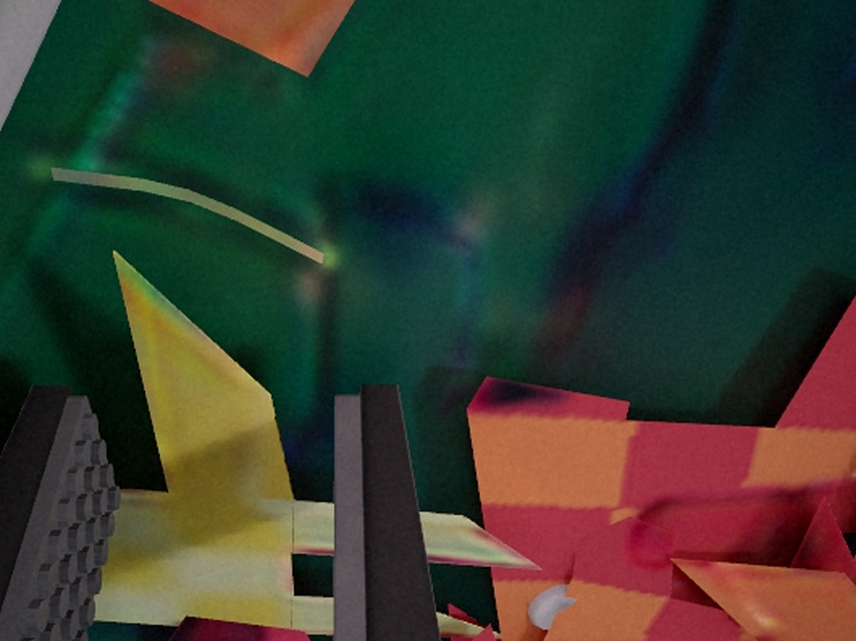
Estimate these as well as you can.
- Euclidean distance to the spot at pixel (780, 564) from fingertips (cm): 12.4
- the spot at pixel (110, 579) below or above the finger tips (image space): below
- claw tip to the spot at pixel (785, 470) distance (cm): 10.4
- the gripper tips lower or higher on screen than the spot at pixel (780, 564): higher
